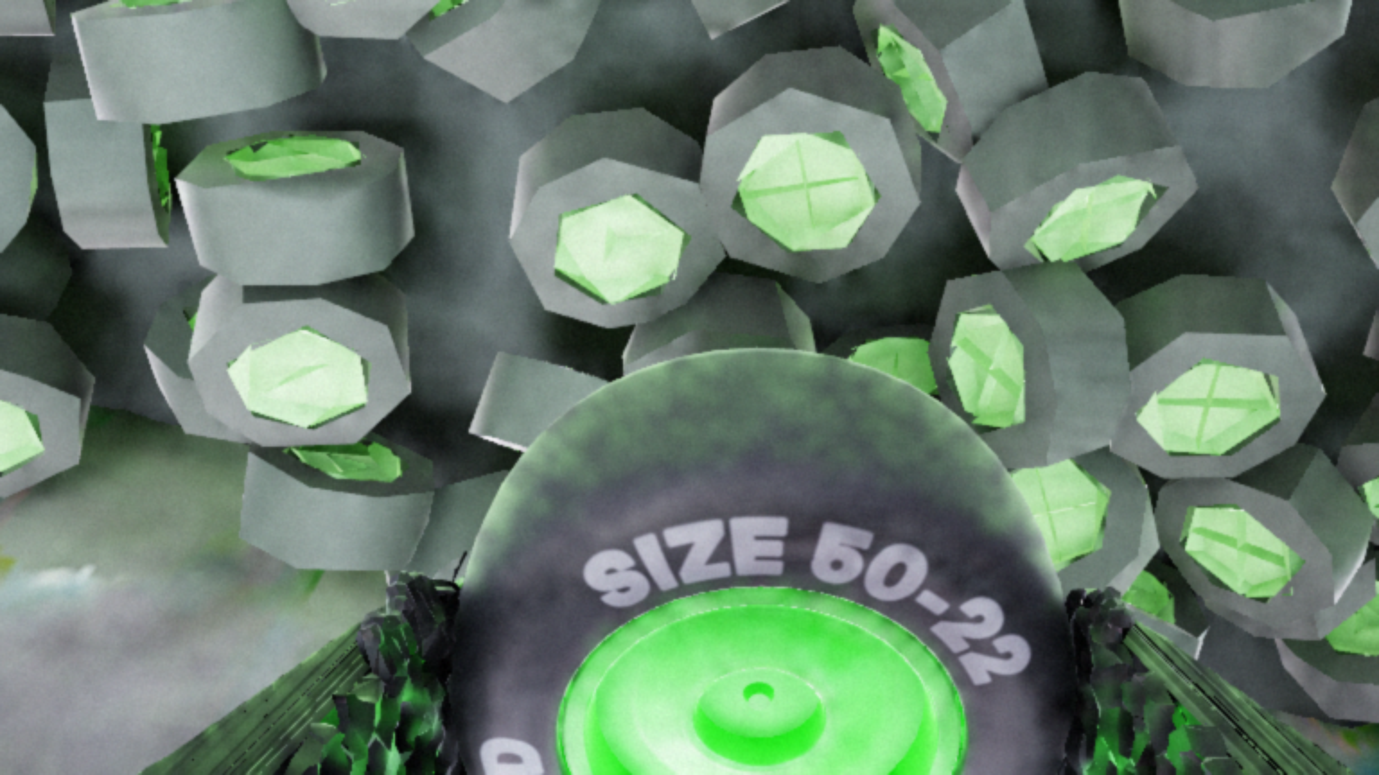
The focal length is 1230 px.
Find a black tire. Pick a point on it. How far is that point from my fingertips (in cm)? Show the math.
Where the fingertips would meet: at (759, 651), depth ≈ 10.2 cm
Black tire: at (740, 497), depth ≈ 8.4 cm
Forward = object depth - fingertip depth = 8.4 - 10.2 = -1.8 cm
Right of the fingertips ≈ -0.2 cm
Down from the fingertips ≈ -1.4 cm
Total distance = sqrt(forward^2 + right^2 + down^2) = sqrt((-1.8)^2 + (-0.2)^2 + (-1.4)^2) = 2.3 cm
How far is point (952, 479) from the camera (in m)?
0.089
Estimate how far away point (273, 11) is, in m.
0.245
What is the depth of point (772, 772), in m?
0.101
